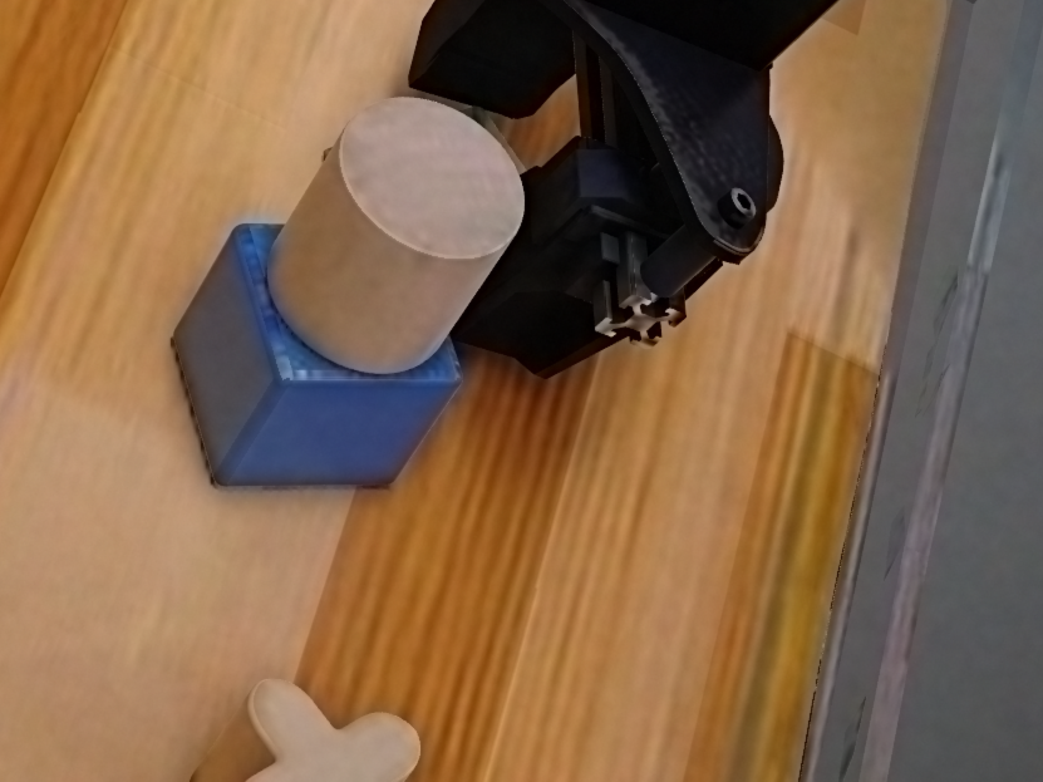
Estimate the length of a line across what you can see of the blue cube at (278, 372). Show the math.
True size ≈ 4.1 cm
Endpoints: (185, 310), (409, 460)
Size in pixels = √((409 − 185)² + (460 − 310)²) = 270 px
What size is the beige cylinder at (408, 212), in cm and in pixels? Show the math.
True size ≈ 4.1 cm
Endpoints: (316, 351), (471, 119)
Size in pixels = √((471 − 316)² + (351 − 119)²) = 279 px
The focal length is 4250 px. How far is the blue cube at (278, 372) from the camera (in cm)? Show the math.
Depth = focal length × true size / size in pixels = 4250 × 4.1 / 270 = 64.5 cm
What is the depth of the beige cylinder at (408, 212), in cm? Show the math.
Depth = focal length × true size / size in pixels = 4250 × 4.1 / 279 = 62.5 cm
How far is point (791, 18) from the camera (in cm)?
62.5
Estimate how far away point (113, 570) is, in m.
0.62
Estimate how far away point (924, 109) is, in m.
0.75
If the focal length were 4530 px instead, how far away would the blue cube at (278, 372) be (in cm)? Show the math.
Depth = focal length × true size / size in pixels = 4530 × 4.1 / 270 = 68.8 cm
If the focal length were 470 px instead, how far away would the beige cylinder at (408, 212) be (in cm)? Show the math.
Depth = focal length × true size / size in pixels = 470 × 4.1 / 279 = 6.9 cm
